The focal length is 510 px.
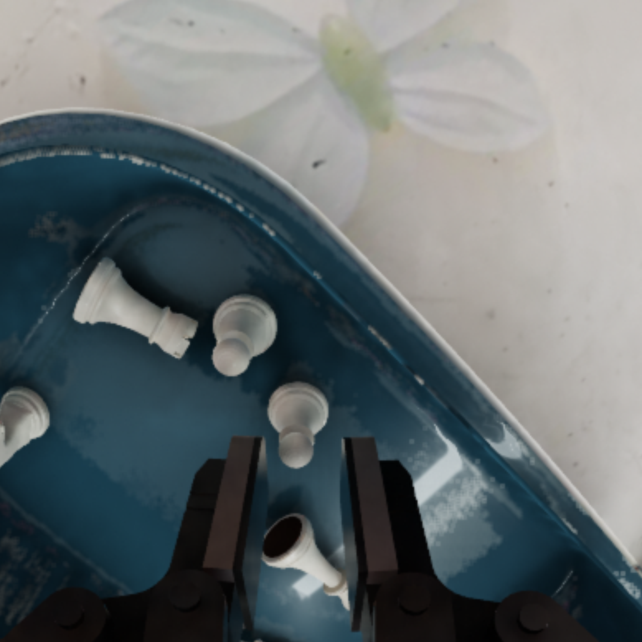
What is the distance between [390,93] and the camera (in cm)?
11.6

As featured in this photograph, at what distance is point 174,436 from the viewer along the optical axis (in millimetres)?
139

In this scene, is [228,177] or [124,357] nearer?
[228,177]

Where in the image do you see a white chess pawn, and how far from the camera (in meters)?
(291, 420), 0.125 meters

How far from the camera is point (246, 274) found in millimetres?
125

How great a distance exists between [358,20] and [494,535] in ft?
0.521

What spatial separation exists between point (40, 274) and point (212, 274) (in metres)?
0.045

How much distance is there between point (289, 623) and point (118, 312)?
129 mm

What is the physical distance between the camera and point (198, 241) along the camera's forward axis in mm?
123

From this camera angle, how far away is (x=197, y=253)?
0.123m

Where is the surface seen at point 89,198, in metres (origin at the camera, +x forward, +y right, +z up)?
(0.106, -0.053, 0.028)

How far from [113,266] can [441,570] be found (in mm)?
141

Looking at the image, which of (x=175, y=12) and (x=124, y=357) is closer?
(x=175, y=12)

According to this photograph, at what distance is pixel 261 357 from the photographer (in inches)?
5.20

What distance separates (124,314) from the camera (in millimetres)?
115

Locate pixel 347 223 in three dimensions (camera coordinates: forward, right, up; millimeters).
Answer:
(126, 7, 24)

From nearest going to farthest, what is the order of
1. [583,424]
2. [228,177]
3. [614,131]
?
[228,177] < [614,131] < [583,424]

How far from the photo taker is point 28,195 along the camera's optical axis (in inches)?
3.27
